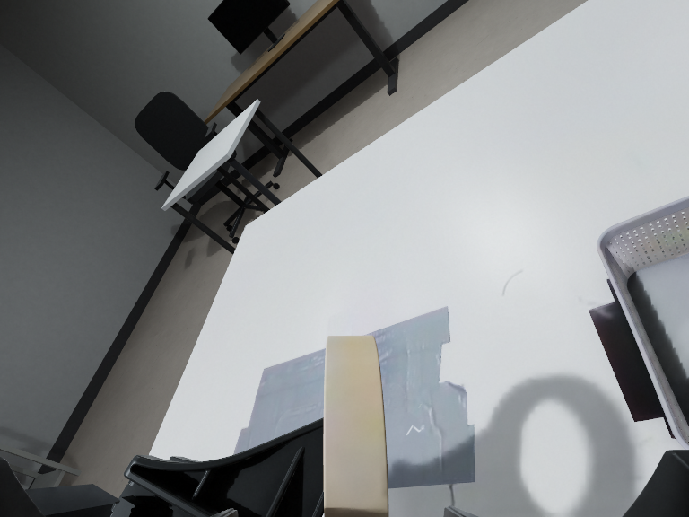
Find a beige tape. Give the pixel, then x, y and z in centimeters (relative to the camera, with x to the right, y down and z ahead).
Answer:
(359,471), at (0.6, 8.0, 15.7)

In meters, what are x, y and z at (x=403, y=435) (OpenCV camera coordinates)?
(0.058, 0.176, 0.416)

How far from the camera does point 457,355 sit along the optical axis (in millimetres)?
432

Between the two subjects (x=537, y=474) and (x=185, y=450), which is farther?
(x=185, y=450)

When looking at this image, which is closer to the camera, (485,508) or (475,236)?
(485,508)

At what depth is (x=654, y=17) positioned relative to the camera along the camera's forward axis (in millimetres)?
548

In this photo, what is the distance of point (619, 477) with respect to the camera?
28.5 centimetres

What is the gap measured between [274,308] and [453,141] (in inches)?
16.56

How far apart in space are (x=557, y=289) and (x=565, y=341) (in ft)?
0.187

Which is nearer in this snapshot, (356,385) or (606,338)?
(356,385)

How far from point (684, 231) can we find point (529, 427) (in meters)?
0.197

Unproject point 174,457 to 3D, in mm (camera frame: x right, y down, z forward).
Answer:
(-106, 124, 262)

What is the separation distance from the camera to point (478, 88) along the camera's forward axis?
74.5 centimetres

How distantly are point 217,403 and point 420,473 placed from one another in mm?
413

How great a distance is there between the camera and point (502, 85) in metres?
0.696

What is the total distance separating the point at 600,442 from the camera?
30.4 centimetres

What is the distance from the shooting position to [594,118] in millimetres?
509

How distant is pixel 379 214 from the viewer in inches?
27.79
